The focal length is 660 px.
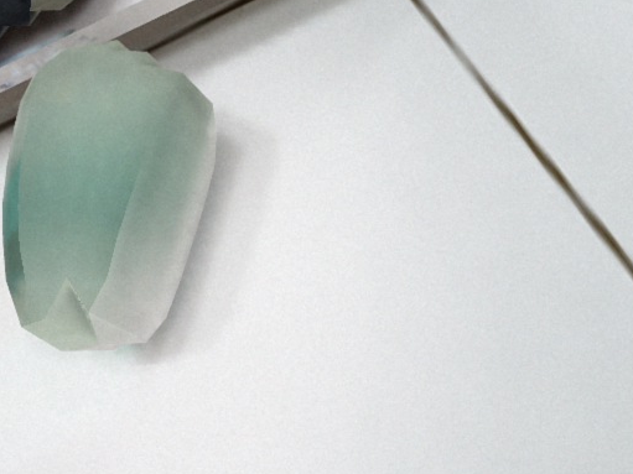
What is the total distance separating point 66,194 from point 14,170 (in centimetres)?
3.4

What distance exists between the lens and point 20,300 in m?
0.29

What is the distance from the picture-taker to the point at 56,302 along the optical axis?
280 mm

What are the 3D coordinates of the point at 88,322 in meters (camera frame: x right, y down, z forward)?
(-0.102, 0.038, 0.296)

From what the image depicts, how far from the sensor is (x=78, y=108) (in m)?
0.30

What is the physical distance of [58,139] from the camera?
296 mm

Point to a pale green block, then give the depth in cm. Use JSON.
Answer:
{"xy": [139, 161], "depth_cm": 29.6}

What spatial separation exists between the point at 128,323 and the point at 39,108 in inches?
4.22

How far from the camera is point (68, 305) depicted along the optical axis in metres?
0.28

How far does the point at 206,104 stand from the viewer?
343 millimetres

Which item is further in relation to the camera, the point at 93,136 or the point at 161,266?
the point at 161,266

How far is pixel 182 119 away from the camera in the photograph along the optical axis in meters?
0.32

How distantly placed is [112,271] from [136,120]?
0.07m

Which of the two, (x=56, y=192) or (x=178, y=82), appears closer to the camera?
(x=56, y=192)

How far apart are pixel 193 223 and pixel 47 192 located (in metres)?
0.09

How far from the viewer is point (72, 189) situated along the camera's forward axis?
11.27 inches

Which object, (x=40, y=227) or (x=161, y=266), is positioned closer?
(x=40, y=227)

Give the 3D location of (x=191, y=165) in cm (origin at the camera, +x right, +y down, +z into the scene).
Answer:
(-6.4, -3.6, 33.4)
